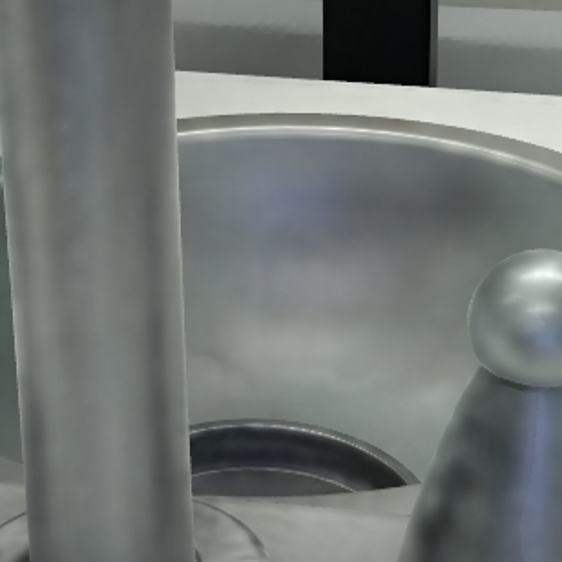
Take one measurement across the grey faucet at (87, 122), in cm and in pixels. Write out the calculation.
Real size ≈ 1.9 cm
Edge pixels: (0, 132), (176, 113)
Size in the image = √((176 - 0)² + (132 - 113)²) = 177 px
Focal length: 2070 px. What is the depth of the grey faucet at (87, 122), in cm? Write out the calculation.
Distance = focal length × real size / size in the image = 2070 × 1.9 / 177 = 22.2 cm
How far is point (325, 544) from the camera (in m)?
0.270
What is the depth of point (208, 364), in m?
0.434
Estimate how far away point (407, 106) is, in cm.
46.0
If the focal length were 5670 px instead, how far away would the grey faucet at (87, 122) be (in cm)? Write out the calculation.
Distance = focal length × real size / size in the image = 5670 × 1.9 / 177 = 60.9 cm
